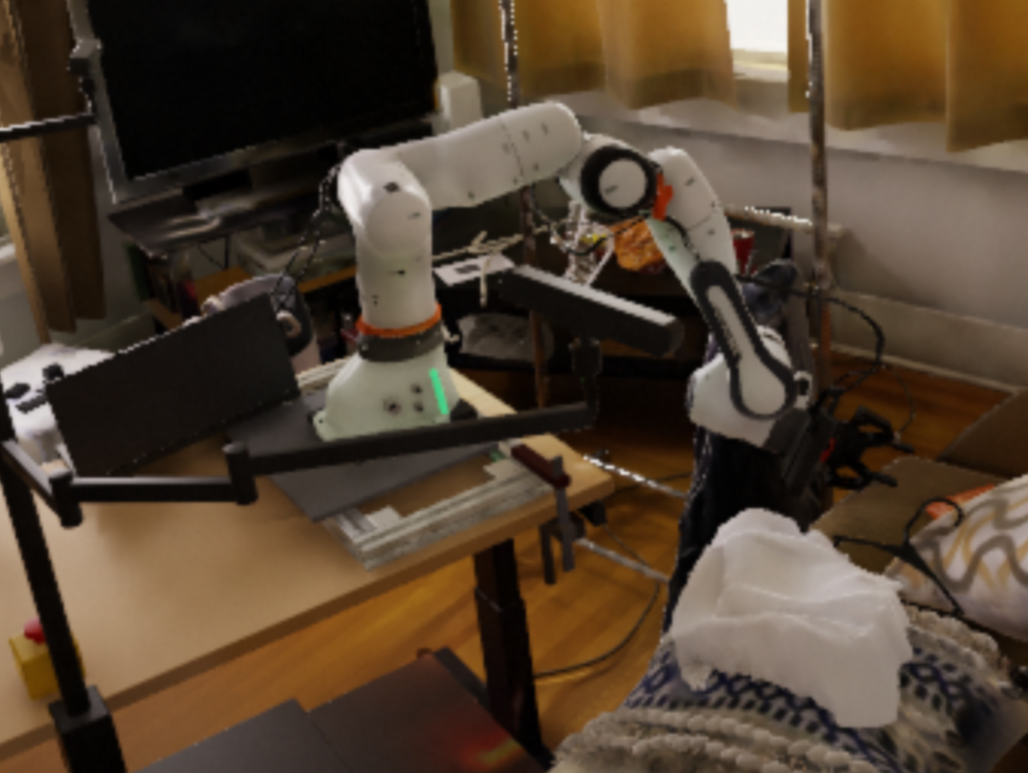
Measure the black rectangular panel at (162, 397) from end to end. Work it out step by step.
Real size ~ 35.5 cm
Opposite edges: (64, 438), (285, 346)
Size in the image = sqrt((285 - 64)**2 + (438 - 346)**2) = 239 px
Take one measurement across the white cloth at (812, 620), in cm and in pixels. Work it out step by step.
Real size ~ 28.7 cm
Opposite edges: (684, 588), (911, 645)
Size in the image = sqrt((911 - 684)**2 + (645 - 588)**2) = 234 px
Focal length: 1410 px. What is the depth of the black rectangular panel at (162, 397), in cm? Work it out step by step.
Depth = focal length * real size / size in the image = 1410 * 35.5 / 239 = 209.4 cm
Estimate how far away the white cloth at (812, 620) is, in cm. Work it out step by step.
Depth = focal length * real size / size in the image = 1410 * 28.7 / 234 = 172.9 cm
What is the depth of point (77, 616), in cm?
182.9
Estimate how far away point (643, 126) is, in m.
3.943
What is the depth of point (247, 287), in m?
3.631
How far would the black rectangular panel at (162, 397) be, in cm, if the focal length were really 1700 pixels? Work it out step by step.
Depth = focal length * real size / size in the image = 1700 * 35.5 / 239 = 252.5 cm
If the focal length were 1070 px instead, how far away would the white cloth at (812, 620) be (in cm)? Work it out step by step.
Depth = focal length * real size / size in the image = 1070 * 28.7 / 234 = 131.2 cm
